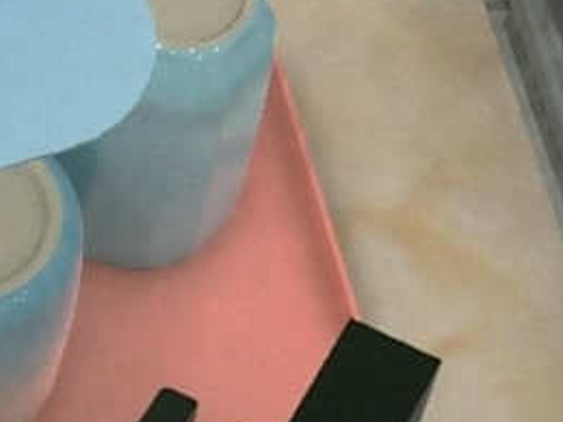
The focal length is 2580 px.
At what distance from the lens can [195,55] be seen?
827mm

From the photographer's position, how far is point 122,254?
90.2 cm

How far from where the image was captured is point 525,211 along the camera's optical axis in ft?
3.170

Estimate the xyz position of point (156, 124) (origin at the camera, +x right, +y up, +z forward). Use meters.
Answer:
(-0.040, 0.028, 0.843)

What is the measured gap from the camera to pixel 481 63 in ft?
3.277

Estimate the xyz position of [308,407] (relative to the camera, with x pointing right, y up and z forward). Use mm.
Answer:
(6, -47, 612)

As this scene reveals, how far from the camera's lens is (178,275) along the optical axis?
35.96 inches

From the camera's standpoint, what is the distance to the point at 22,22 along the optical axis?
36.9 cm

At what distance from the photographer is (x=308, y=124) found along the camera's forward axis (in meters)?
0.966

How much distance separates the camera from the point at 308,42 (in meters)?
0.986

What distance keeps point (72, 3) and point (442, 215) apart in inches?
23.36

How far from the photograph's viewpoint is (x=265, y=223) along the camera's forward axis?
0.933 metres

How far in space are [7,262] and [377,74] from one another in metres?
0.232

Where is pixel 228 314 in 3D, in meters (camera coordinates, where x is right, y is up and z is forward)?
(-0.019, -0.037, 0.909)
